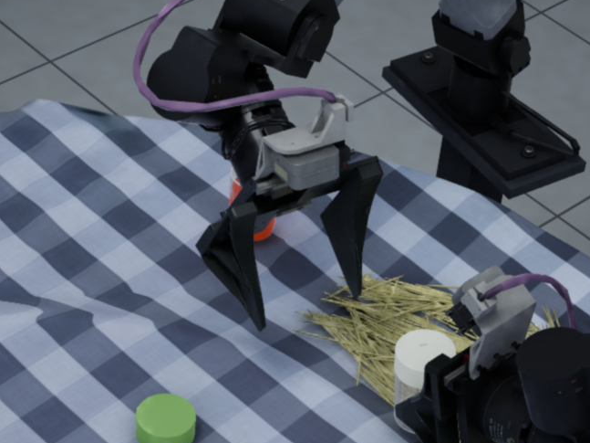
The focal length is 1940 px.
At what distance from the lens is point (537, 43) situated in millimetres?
3435

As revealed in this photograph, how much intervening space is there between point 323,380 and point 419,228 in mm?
257

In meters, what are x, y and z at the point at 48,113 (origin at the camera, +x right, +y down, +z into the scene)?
(-0.250, -0.109, 1.974)

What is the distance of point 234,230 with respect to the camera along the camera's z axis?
150.9 cm

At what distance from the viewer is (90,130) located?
6.402 feet

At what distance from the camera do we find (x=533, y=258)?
186.5 cm

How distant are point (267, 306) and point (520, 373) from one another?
40.2cm

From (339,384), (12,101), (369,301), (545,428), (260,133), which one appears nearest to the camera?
(545,428)

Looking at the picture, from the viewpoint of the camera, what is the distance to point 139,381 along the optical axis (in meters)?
1.662

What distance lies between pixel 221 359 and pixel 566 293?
342 millimetres

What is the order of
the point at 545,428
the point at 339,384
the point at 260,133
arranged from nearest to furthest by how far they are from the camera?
the point at 545,428
the point at 260,133
the point at 339,384

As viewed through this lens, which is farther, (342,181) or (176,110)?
(342,181)

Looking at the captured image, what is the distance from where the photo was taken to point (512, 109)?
6.567 ft

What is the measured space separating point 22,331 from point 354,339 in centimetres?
29.9

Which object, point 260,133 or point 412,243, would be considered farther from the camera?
point 412,243

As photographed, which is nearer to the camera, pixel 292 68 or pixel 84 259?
pixel 292 68

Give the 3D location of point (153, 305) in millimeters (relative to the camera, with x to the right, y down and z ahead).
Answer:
(-128, 76, 1758)

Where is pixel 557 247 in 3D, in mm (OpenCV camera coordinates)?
(255, 26, 1879)

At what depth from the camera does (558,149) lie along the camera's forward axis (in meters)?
1.948

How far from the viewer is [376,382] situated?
1.714m

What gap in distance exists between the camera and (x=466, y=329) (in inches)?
58.89

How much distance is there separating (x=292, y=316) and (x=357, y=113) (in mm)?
1493

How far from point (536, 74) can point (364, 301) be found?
1.635 meters
